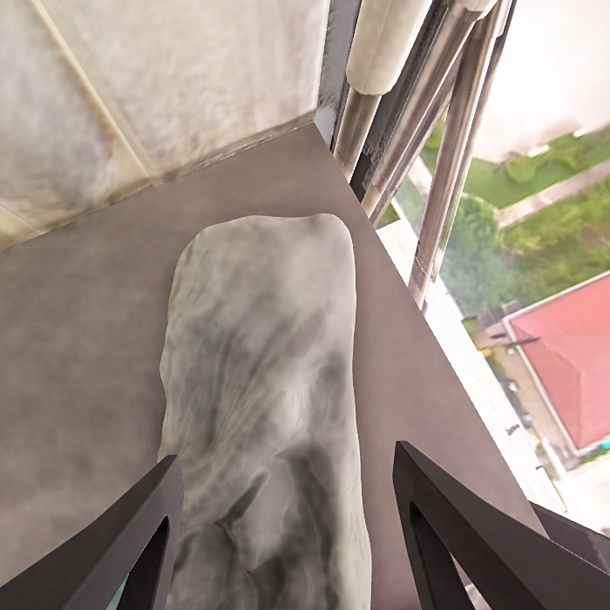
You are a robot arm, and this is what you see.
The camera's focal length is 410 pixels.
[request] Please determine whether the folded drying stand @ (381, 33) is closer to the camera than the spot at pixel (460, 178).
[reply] Yes.
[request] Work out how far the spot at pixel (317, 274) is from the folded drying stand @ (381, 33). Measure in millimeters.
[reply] My estimate is 95 millimeters.
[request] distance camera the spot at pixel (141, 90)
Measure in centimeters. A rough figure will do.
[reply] 18 centimeters, roughly.
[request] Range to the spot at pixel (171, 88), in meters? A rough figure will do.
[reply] That's 0.20 meters.
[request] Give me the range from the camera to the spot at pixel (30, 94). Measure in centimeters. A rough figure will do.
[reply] I'd say 17 centimeters.
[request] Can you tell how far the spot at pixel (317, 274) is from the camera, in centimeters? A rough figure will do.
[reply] I'd estimate 18 centimeters.
